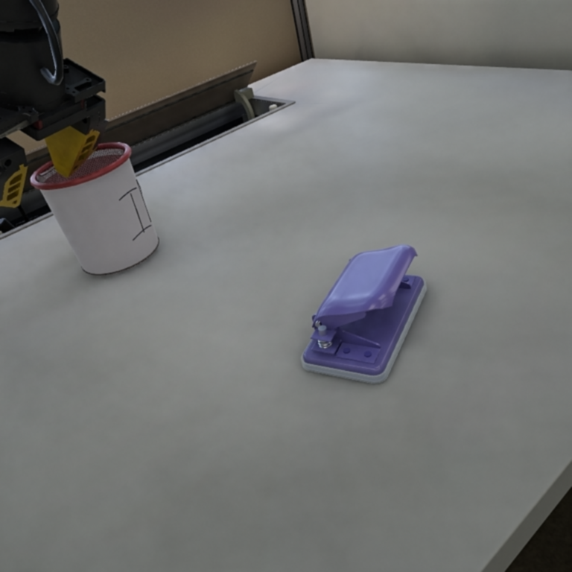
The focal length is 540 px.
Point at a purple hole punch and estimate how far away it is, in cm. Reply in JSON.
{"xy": [365, 313], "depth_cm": 32.0}
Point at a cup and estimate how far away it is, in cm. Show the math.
Pixel: (124, 237)
Endpoints: (59, 225), (142, 196)
Apparent span = √((142 − 59)² + (225 − 196)²) = 88 px
True span ≈ 7.8 cm
Distance from the camera = focal length × true span / apparent span = 540 × 7.8 / 88 = 47.9 cm
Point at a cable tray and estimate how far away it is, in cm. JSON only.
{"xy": [195, 136], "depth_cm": 89.5}
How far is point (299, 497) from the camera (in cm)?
27.7
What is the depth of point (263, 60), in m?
1.032
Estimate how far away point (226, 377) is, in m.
0.363
